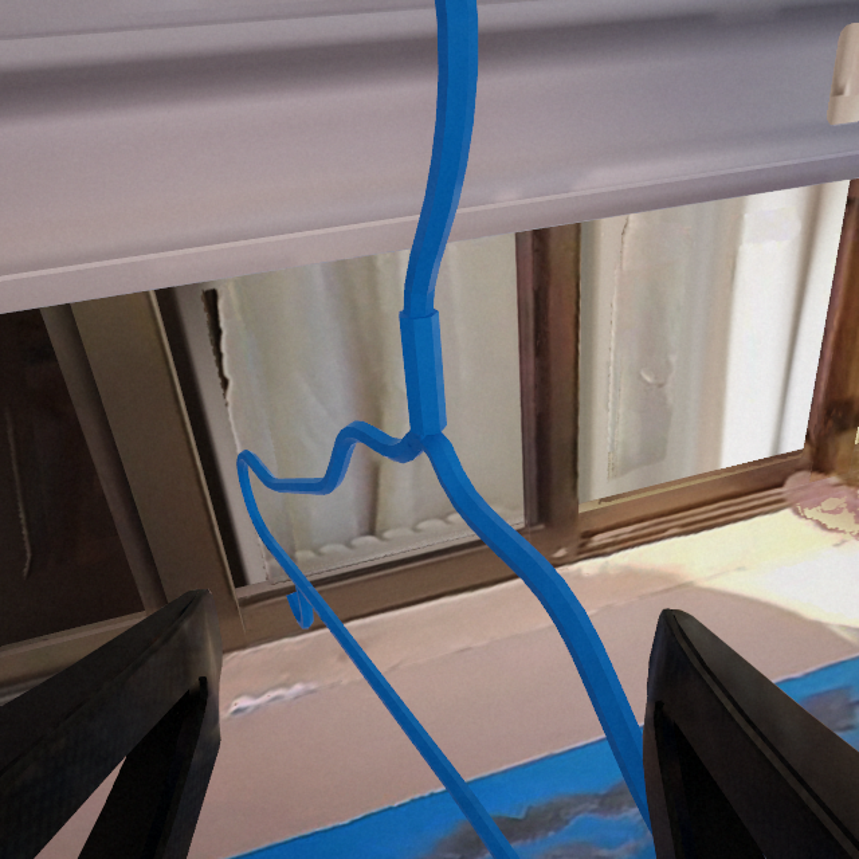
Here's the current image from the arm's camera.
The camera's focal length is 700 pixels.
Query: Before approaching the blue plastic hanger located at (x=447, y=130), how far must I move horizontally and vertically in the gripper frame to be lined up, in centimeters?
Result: It's 0.1 cm to the right and 6.4 cm up in the gripper's frame.
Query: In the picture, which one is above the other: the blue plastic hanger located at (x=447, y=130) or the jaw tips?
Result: In the picture, the blue plastic hanger located at (x=447, y=130) is above the jaw tips.
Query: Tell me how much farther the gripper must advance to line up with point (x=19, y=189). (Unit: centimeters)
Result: 4.2 cm.
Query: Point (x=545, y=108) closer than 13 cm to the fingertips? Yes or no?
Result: yes
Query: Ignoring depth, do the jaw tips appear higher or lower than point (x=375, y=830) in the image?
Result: The jaw tips are higher in the image.
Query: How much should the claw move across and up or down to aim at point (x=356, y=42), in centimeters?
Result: 1.5 cm to the left and 7.6 cm up.
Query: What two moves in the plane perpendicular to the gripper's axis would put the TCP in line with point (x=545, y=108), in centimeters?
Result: The alignment correction needed for point (x=545, y=108) in gripper coordinates is 1.9 cm to the right and 6.5 cm up.
